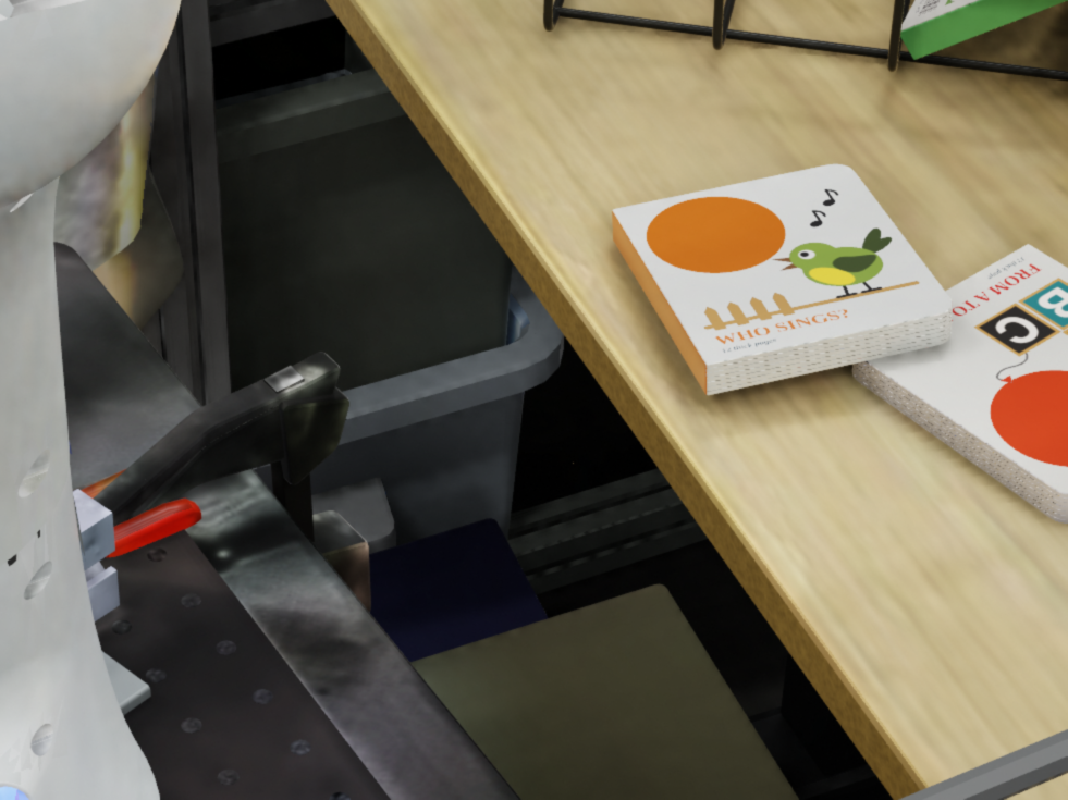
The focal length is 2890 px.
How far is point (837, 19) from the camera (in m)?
1.133
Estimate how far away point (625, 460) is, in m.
2.055
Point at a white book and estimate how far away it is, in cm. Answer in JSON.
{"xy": [720, 296], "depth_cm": 97.1}
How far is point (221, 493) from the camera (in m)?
1.006
